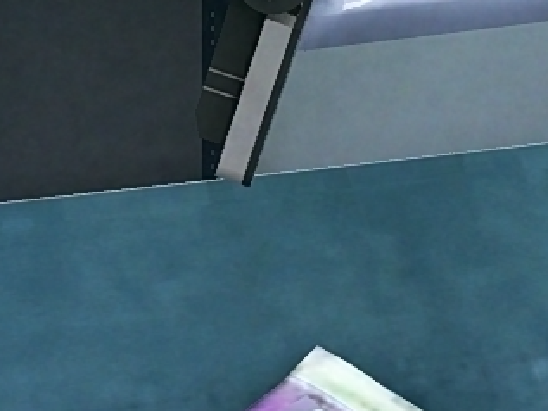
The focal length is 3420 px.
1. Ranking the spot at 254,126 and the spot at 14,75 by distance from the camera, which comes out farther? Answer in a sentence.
Of the spot at 254,126 and the spot at 14,75, the one with the larger depth is the spot at 14,75.
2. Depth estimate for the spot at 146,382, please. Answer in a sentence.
As far as I can tell, the spot at 146,382 is 774 millimetres from the camera.
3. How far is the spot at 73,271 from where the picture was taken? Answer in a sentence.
The distance from the camera to the spot at 73,271 is 799 millimetres.
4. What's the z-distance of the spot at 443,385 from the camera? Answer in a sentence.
From the lens, the spot at 443,385 is about 775 millimetres away.
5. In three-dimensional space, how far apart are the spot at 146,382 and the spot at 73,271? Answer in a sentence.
Between the spot at 146,382 and the spot at 73,271, the distance is 39 millimetres.
